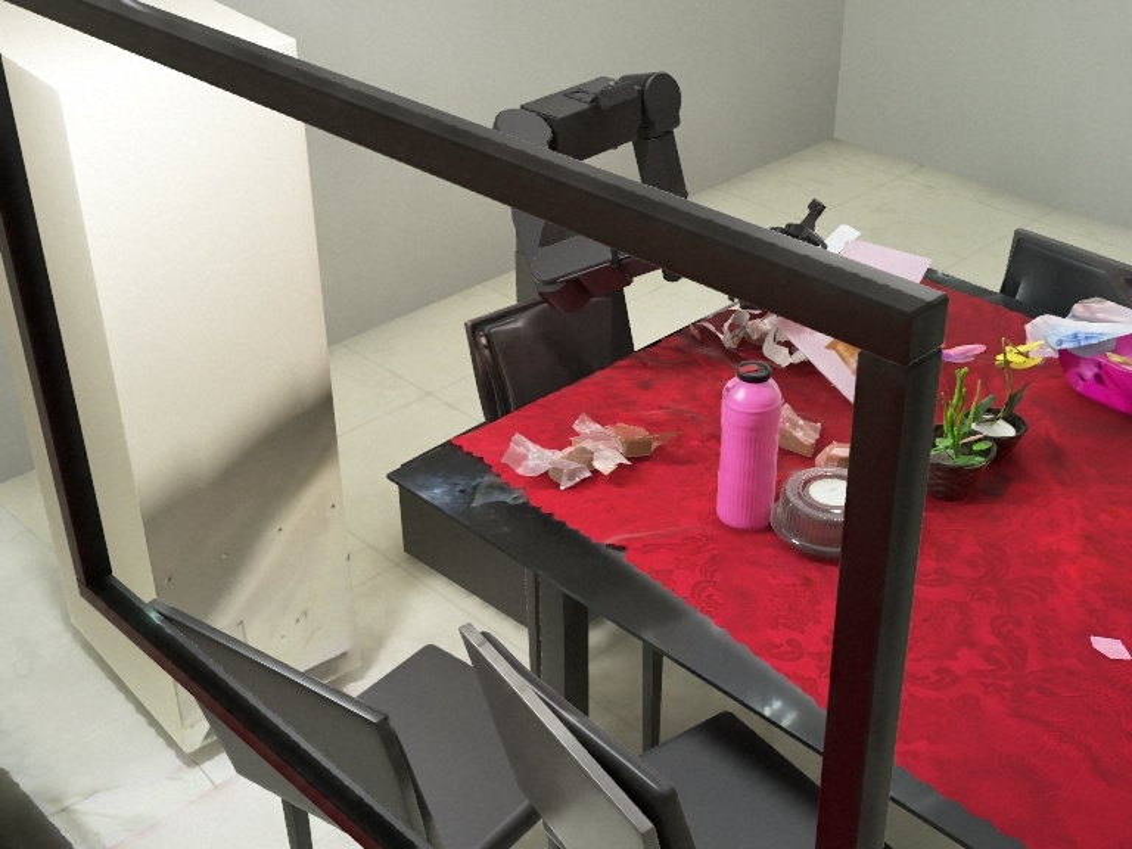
A string stretched from the dark woven flower pot located at x=972, y=453 to the tall pink bottle located at x=755, y=406 would measure 0.49 meters.
The tall pink bottle located at x=755, y=406 has a width of 0.10 meters.
